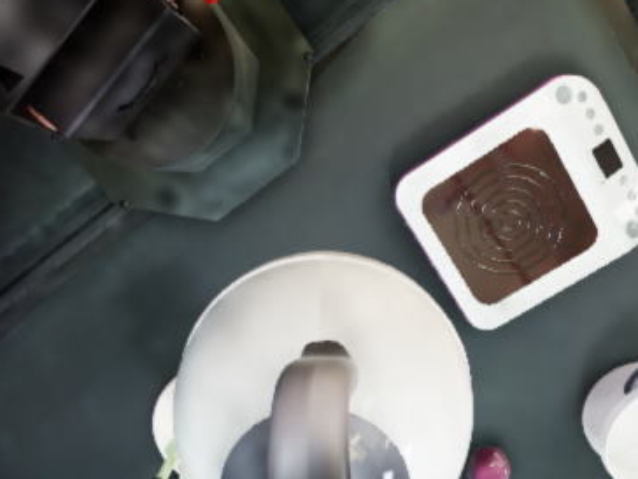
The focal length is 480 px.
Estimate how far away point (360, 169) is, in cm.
41.8
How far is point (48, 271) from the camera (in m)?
0.44
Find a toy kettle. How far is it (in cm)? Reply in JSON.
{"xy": [346, 332], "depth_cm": 15.5}
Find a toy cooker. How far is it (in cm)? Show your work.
Location: (488, 235)
Edge pixels: (431, 263), (625, 142)
Span in pixels = √((625 - 431)² + (263 - 142)²) = 229 px
Actual span ≈ 18.3 cm
Depth = focal length · actual span / span in pixels = 480 · 18.3 / 229 = 38.4 cm
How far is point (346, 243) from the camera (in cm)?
43.3
